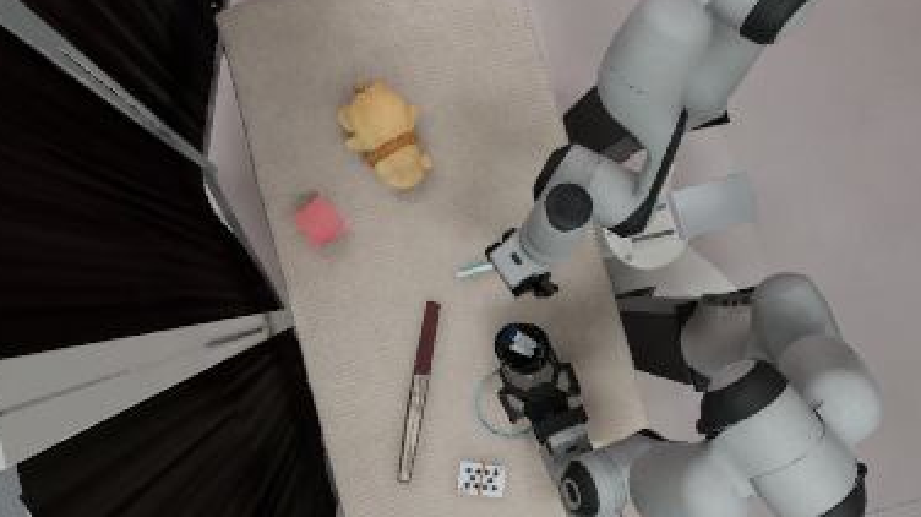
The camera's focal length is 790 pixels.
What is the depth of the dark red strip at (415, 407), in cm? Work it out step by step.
True span ≈ 32.9 cm
Endpoints: (403, 482), (433, 301)
Span in the image = √((433 − 403)² + (482 − 301)²) = 183 px
Distance from the camera = focal length × true span ÷ span in the image = 790 × 32.9 ÷ 183 = 142.0 cm
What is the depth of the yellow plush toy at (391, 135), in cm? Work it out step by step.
True span ≈ 18.1 cm
Endpoints: (355, 99), (424, 168)
Span in the image = √((424 − 355)² + (168 − 99)²) = 98 px
Distance from the camera = focal length × true span ÷ span in the image = 790 × 18.1 ÷ 98 = 145.9 cm
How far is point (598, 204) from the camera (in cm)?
118.5
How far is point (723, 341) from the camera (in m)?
1.388
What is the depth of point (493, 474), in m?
1.461
